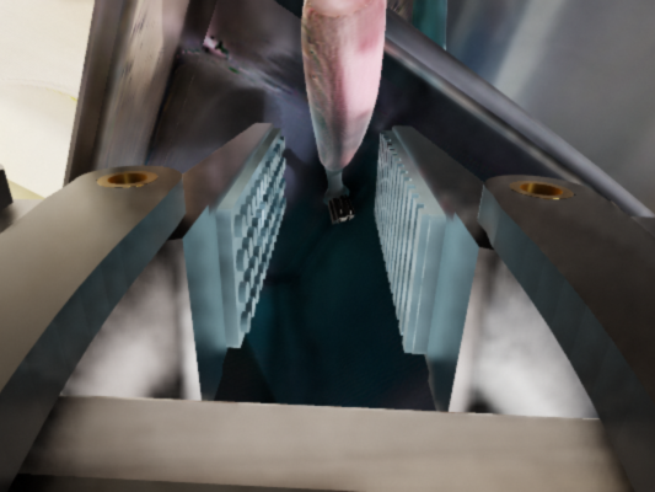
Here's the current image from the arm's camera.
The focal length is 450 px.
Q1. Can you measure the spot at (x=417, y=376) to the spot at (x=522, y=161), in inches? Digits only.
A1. 3.0

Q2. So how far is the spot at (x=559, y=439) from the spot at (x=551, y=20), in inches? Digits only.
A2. 8.9

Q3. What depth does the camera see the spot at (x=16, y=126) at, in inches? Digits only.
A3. 7.0

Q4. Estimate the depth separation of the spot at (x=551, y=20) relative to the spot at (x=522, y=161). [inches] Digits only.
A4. 2.8

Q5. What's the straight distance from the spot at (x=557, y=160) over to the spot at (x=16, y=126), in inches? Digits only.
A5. 7.8

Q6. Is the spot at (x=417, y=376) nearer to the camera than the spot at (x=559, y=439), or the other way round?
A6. spot at (x=559, y=439)

